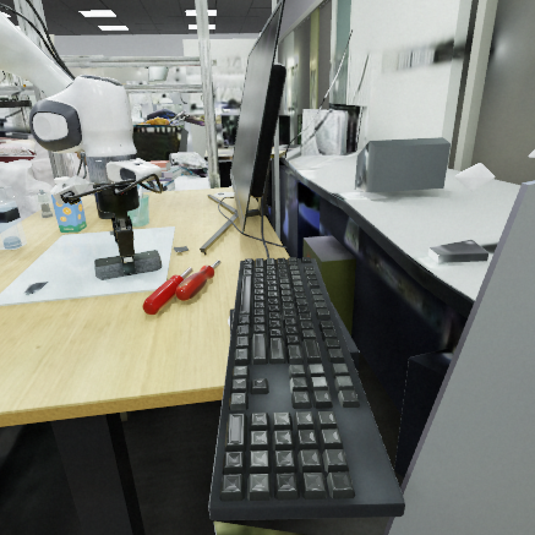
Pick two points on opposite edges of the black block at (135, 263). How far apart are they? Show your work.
Real span ≈ 12.6 cm
Edges: (94, 270), (161, 260)
Span in pixels = √((161 − 94)² + (270 − 260)²) = 68 px
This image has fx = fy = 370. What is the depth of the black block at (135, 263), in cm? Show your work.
Depth = focal length × real span ÷ span in pixels = 370 × 12.6 ÷ 68 = 68.6 cm
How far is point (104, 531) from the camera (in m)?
0.64
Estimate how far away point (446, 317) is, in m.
1.03
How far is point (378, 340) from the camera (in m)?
1.49
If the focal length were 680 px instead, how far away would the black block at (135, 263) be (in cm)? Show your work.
Depth = focal length × real span ÷ span in pixels = 680 × 12.6 ÷ 68 = 126.0 cm
